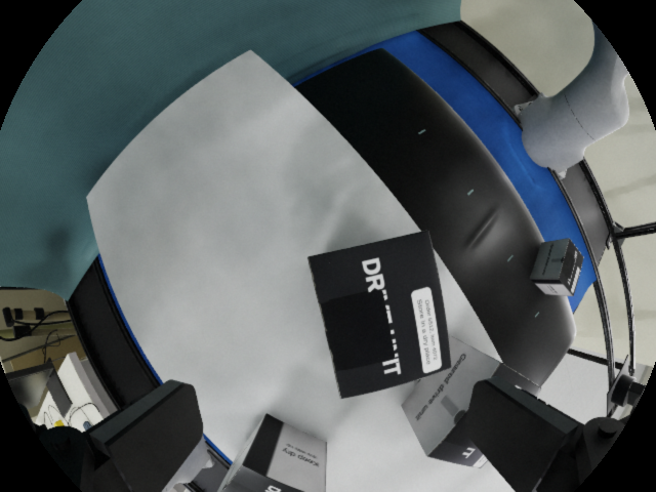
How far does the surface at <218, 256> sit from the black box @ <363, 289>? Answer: approx. 10.0 centimeters
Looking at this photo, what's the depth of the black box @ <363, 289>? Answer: approx. 8.4 centimeters
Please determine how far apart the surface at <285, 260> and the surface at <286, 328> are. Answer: approx. 4.1 centimeters
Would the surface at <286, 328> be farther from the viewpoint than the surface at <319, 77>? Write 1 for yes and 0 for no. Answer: 0
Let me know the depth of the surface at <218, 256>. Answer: approx. 14.0 centimeters
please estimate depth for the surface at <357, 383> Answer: approx. 8.0 centimeters
